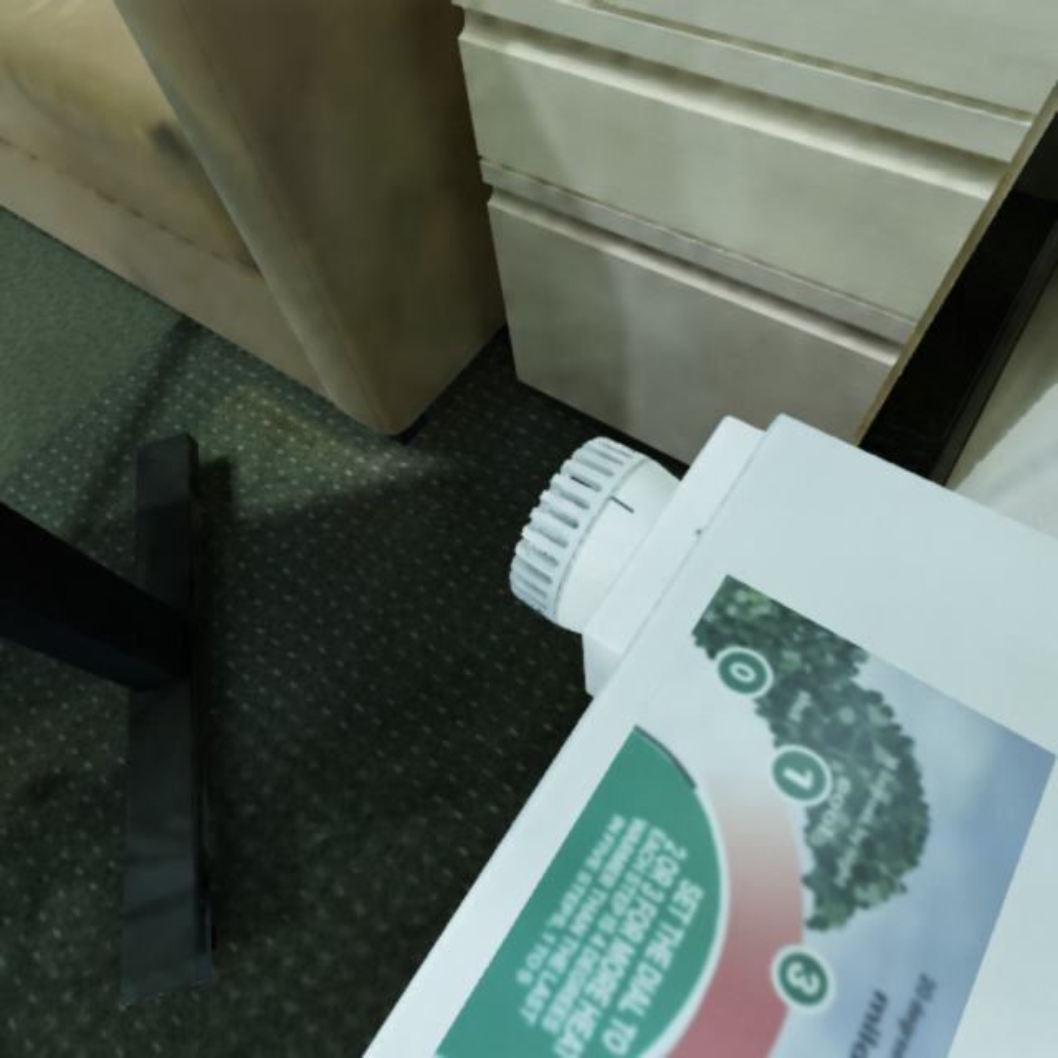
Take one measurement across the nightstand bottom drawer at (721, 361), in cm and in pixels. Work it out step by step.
Physical size: about 37.8 cm
Opposite edges: (501, 279), (864, 414)
Size in the image = sqrt((864 - 501)^2 + (414 - 279)^2) = 387 px
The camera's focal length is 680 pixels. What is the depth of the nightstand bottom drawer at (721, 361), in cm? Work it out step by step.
Depth = focal length * physical size / size in the image = 680 * 37.8 / 387 = 66.4 cm
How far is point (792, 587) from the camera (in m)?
0.16
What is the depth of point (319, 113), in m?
0.54
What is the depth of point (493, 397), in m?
0.94
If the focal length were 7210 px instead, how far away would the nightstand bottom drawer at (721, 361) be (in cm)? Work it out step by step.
Depth = focal length * physical size / size in the image = 7210 * 37.8 / 387 = 704.2 cm
